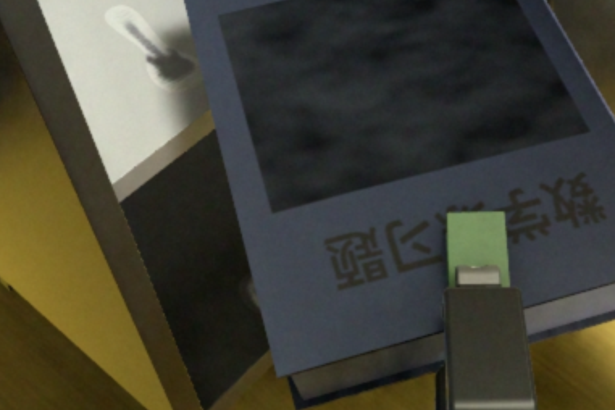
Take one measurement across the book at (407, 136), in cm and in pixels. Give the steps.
Real size: about 16.6 cm
Edge pixels: (229, 181), (598, 89)
Size in the image = sqrt((598 - 229)^2 + (181 - 89)^2) = 380 px
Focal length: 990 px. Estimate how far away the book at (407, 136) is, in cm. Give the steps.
Distance from the camera = focal length * real size / size in the image = 990 * 16.6 / 380 = 43.2 cm
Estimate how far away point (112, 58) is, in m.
0.535
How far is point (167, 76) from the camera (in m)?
0.524
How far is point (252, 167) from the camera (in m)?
0.419
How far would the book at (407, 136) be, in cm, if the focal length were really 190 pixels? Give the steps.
Distance from the camera = focal length * real size / size in the image = 190 * 16.6 / 380 = 8.3 cm
